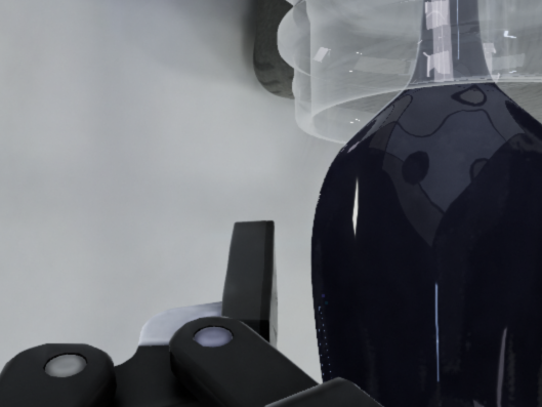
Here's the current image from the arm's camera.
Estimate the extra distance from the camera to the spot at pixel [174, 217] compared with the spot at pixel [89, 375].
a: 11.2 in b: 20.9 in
b: 20.9 in
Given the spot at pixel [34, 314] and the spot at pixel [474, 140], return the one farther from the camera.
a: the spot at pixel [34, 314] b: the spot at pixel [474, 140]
a: the spot at pixel [34, 314]
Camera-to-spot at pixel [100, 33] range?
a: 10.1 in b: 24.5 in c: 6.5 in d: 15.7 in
b: 24.5 in
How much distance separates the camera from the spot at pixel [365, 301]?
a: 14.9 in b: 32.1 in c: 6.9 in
c: 6.9 in
